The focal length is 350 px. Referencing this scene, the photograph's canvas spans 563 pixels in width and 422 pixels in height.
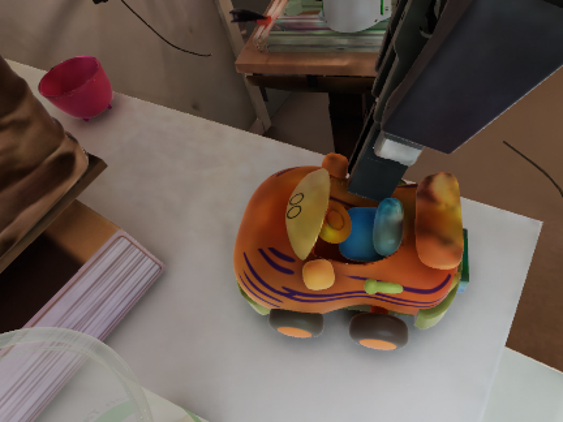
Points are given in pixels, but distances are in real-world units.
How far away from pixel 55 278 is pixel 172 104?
1.303 metres

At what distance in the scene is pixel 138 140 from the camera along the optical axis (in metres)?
0.319

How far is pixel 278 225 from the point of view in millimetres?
163

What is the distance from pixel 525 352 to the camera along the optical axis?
1.062 metres

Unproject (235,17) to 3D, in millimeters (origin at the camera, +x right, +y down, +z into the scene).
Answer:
(-126, -540, 1025)

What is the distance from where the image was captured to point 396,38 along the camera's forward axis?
0.119 metres

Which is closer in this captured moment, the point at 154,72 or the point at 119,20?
the point at 119,20

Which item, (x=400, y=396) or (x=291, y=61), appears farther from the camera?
(x=291, y=61)

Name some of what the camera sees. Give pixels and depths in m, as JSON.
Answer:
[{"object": "pink cup", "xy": [89, 97], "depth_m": 0.329}]

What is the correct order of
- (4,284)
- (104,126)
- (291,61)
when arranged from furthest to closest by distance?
(291,61) → (104,126) → (4,284)

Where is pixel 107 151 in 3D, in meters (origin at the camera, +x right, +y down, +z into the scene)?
(-0.151, -0.051, 0.319)

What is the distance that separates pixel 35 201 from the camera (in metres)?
0.178

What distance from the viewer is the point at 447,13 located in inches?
3.32

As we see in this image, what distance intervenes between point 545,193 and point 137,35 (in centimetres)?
162.0

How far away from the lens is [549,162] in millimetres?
1442

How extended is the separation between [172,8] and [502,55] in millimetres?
1401

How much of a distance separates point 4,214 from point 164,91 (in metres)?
1.274

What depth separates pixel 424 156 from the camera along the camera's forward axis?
1599 millimetres
